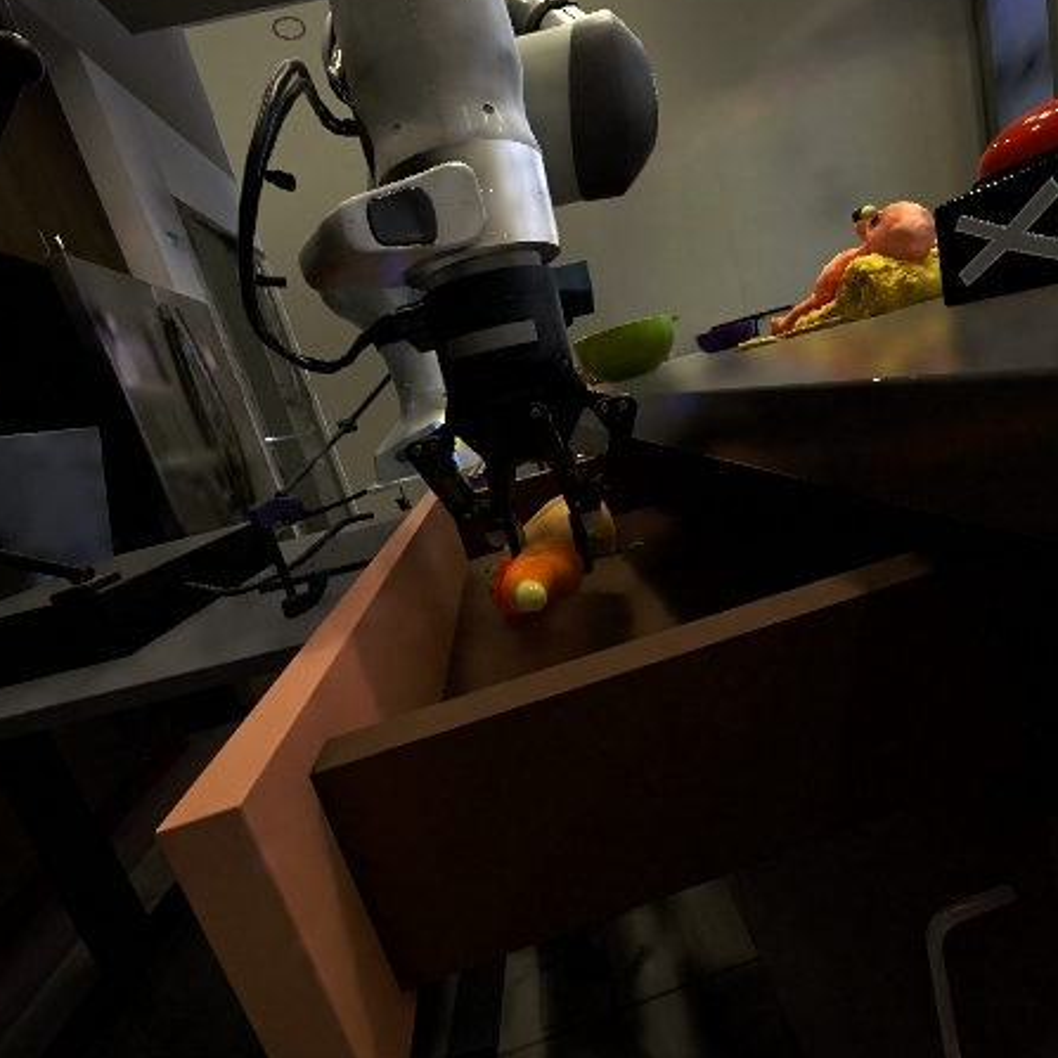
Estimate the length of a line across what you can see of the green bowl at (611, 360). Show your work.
True size ≈ 17.0 cm
Opposite edges: (580, 366), (674, 337)
Apparent size = √((674 - 580)² + (366 - 337)²) = 98 px
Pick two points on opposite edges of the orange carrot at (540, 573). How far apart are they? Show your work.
True size ≈ 3.5 cm
Opposite edges: (529, 544), (552, 601)
Apparent size = √((552 - 529)² + (601 - 544)²) = 61 px
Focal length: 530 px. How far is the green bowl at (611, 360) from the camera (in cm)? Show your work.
Depth = focal length × true size / apparent size = 530 × 17.0 / 98 = 91.9 cm
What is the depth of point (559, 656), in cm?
31.7
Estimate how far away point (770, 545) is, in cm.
39.3
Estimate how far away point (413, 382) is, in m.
0.89
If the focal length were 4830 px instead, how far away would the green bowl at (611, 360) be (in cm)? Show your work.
Depth = focal length × true size / apparent size = 4830 × 17.0 / 98 = 837.9 cm
